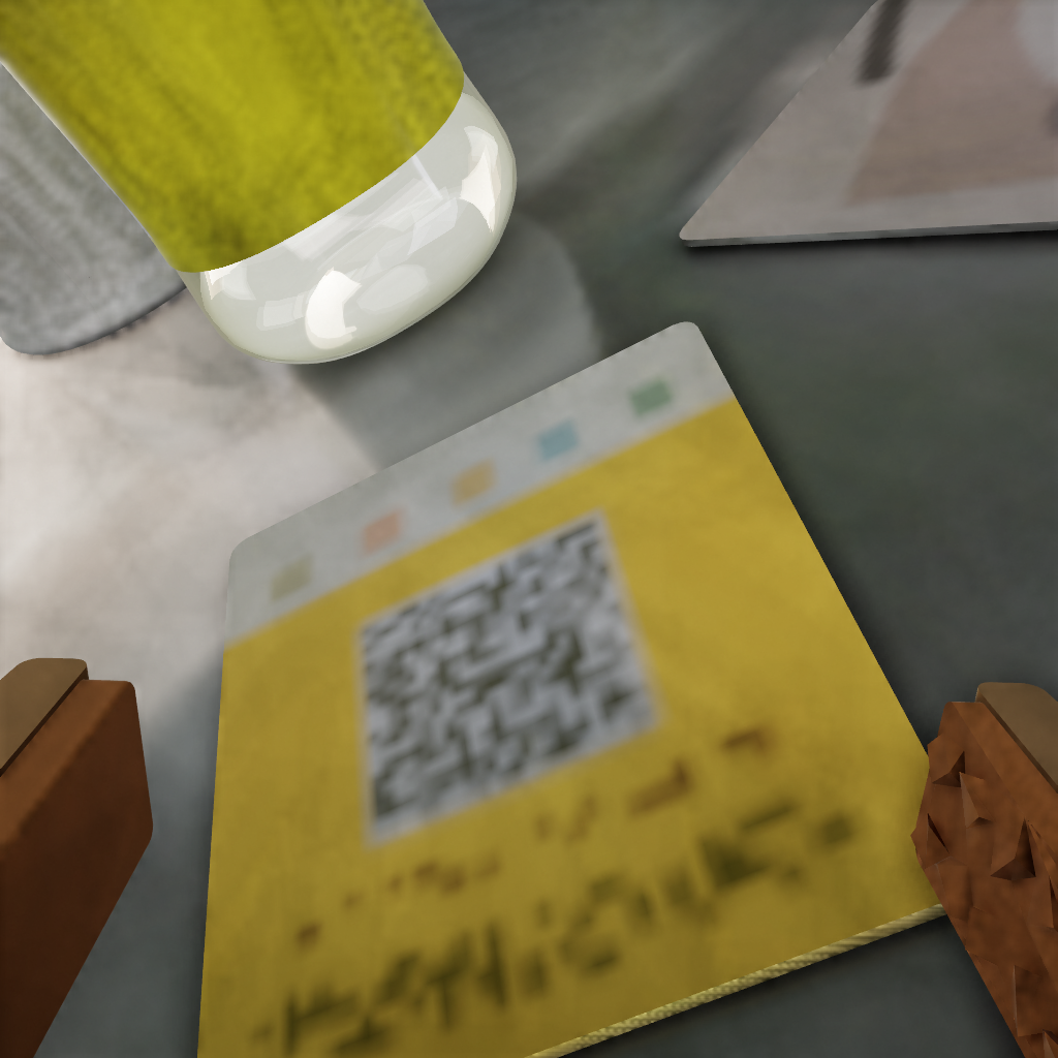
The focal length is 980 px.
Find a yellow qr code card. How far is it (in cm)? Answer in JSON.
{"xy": [660, 739], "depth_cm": 9.9}
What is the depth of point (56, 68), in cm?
13.0
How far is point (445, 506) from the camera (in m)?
0.14
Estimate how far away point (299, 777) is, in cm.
11.7
